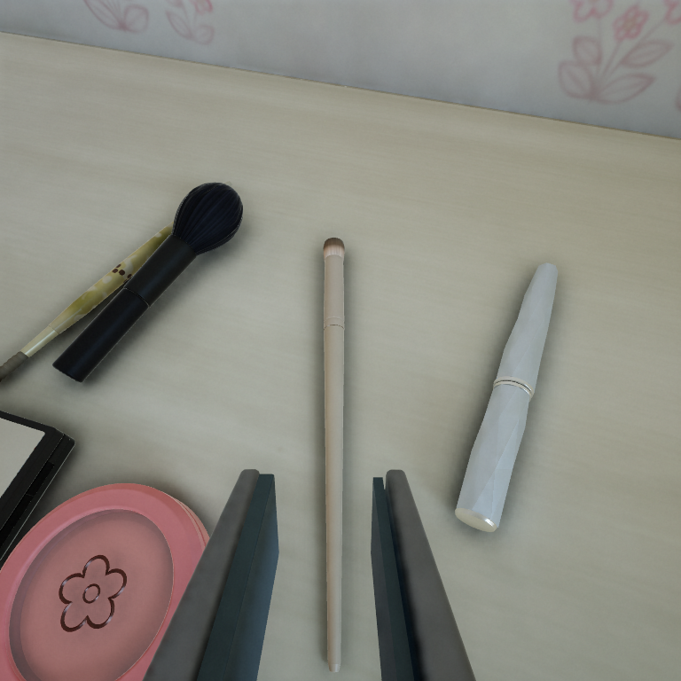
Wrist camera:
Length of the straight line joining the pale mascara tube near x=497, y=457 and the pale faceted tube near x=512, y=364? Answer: 0.037 meters
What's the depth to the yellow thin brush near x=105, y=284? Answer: 0.180 meters
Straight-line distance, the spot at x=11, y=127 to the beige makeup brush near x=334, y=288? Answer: 0.249 meters
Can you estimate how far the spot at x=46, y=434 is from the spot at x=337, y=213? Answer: 0.158 meters
